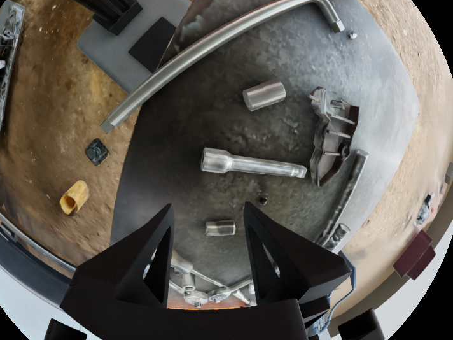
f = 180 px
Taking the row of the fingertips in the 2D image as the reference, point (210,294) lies below it.
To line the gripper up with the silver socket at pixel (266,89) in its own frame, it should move 56 millimetres to the right and 72 millimetres up.
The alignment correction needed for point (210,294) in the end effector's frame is 4 millimetres to the right and 325 millimetres down.
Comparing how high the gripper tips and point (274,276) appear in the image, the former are higher.
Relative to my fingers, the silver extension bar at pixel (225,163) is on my right.
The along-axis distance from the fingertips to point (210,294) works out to 53 millimetres.
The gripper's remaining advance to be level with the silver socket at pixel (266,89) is 75 millimetres.
